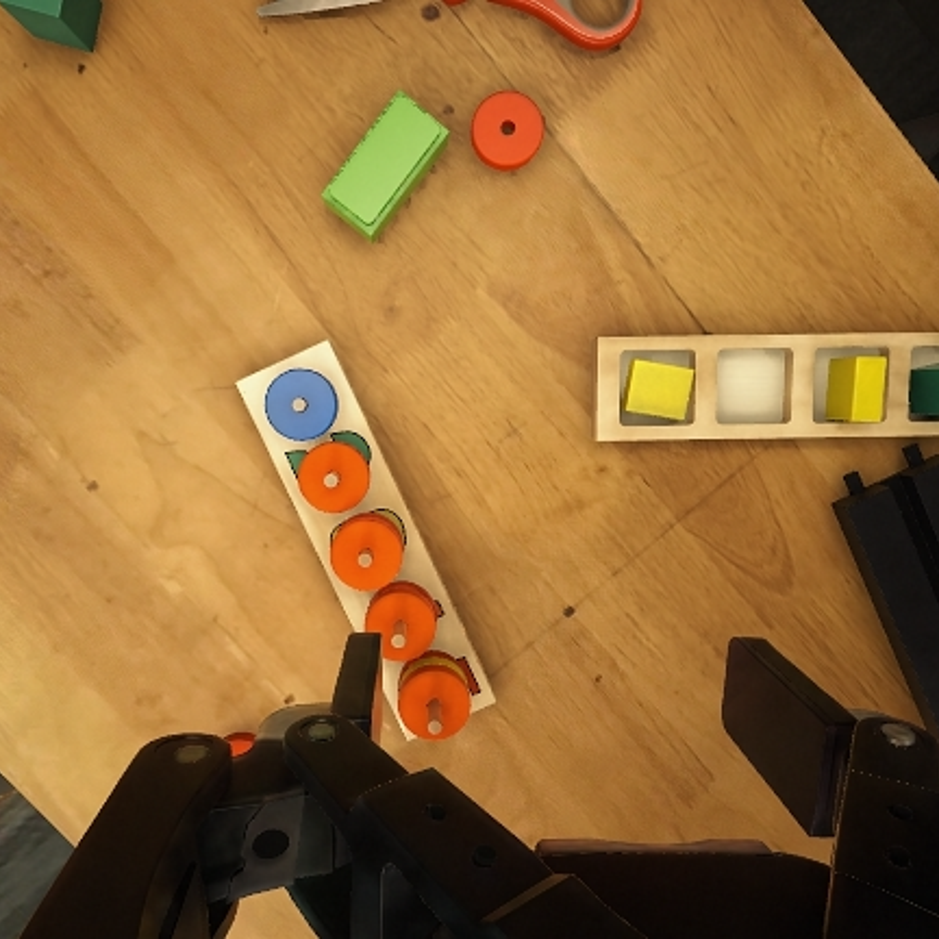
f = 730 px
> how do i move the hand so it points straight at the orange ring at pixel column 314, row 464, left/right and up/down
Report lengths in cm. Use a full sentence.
Lining up the fingers on the orange ring at pixel column 314, row 464 means moving them 7.9 centimetres left and 0.5 centimetres up.
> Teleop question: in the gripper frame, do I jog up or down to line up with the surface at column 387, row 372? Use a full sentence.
For pointing at the surface at column 387, row 372, the required vertical shift in the gripper's frame is up.
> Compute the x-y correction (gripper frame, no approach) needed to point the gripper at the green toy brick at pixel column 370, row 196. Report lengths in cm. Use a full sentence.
Aligning the claw with the green toy brick at pixel column 370, row 196 in the tool frame takes 4.8 centimetres left and 13.5 centimetres up.
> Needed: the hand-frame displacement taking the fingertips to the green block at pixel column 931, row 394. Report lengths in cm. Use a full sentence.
Relative to the gripper's fingertips, the green block at pixel column 931, row 394 is positioned 23.5 centimetres right, 3.9 centimetres up and 20.8 centimetres forward.
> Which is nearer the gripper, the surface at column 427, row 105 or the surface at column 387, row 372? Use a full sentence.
Between the surface at column 427, row 105 and the surface at column 387, row 372, the end-of-arm tool is nearest to the surface at column 387, row 372.
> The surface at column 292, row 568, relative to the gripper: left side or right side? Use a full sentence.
The surface at column 292, row 568 lies to the gripper's left.
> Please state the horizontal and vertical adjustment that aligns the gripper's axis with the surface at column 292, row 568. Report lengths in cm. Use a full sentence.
The alignment correction needed for the surface at column 292, row 568 in the tool frame is 9.4 centimetres left and 5.6 centimetres down.
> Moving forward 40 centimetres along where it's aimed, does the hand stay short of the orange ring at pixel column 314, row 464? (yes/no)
No.
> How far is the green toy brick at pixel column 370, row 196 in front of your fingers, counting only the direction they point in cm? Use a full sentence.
The along-axis distance from the fingertips to the green toy brick at pixel column 370, row 196 works out to 22.0 centimetres.
